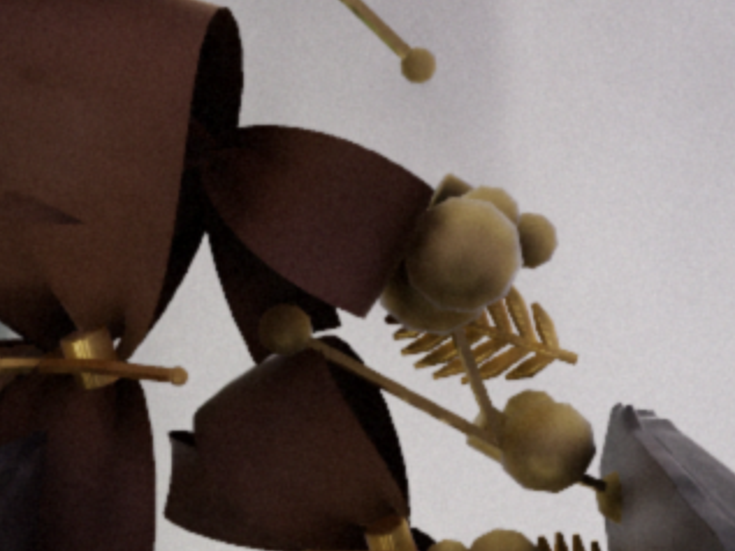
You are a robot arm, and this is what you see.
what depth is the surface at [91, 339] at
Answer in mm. 134
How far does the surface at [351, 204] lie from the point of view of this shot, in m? 0.122
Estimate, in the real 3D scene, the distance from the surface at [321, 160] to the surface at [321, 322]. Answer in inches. 0.9
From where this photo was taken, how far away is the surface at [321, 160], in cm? 12.2
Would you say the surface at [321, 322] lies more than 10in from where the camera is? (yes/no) No.
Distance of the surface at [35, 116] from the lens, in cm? 11.9
